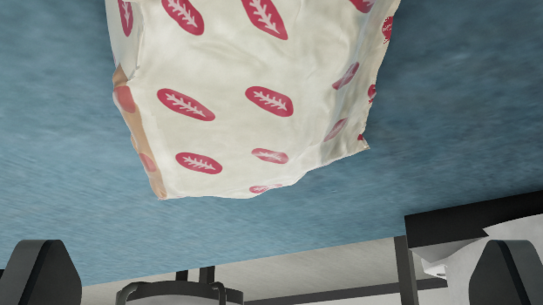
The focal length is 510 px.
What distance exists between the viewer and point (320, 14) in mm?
125

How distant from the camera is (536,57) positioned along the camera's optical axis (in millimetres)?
178

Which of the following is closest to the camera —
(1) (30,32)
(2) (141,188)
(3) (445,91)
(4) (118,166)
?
(1) (30,32)

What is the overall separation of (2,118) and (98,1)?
94 mm

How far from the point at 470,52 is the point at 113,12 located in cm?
11.8

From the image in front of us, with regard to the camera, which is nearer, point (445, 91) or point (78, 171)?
point (445, 91)

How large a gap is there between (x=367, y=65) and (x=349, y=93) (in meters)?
0.01

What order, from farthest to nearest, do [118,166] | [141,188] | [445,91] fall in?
1. [141,188]
2. [118,166]
3. [445,91]

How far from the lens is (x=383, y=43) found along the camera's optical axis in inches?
6.72

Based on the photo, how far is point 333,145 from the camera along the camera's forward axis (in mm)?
213

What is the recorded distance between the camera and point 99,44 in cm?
17.1

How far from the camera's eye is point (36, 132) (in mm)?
227

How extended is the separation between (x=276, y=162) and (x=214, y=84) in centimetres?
6.2

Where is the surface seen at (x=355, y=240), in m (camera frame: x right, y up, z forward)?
(0.063, -0.066, 0.384)

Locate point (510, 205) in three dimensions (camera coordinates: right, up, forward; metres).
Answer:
(0.140, -0.031, 0.299)

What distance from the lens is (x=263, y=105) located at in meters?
0.16

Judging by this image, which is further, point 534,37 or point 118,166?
point 118,166

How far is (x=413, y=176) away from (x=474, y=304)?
0.17m

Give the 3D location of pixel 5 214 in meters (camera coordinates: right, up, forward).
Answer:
(-0.168, -0.039, 0.326)

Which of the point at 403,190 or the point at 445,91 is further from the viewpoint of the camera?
the point at 403,190

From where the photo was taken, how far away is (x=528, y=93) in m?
0.20

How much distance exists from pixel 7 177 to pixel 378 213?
8.54 inches

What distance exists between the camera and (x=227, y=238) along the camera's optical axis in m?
0.38
